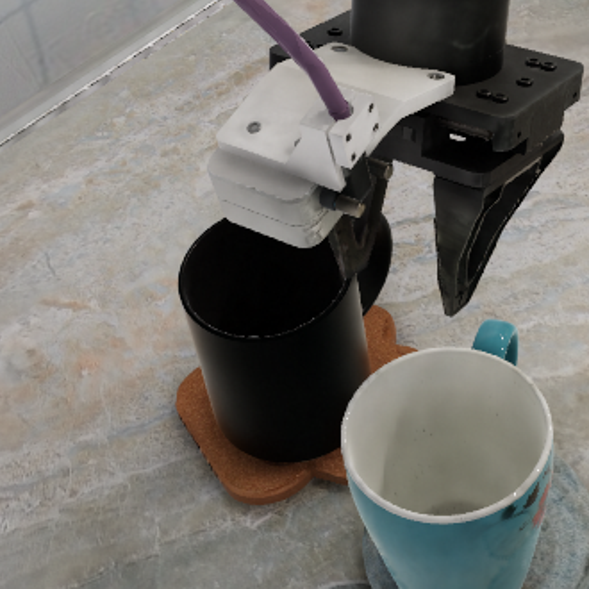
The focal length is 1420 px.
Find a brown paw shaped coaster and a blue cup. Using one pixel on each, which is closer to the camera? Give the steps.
Brown paw shaped coaster: at (190, 406), depth ≈ 71.4 cm
Blue cup: at (441, 522), depth ≈ 52.8 cm
Compare the depths: 52.8 < 71.4
Answer: blue cup
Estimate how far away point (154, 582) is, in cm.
65.5
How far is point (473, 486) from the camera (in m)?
0.631
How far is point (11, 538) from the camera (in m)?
0.684
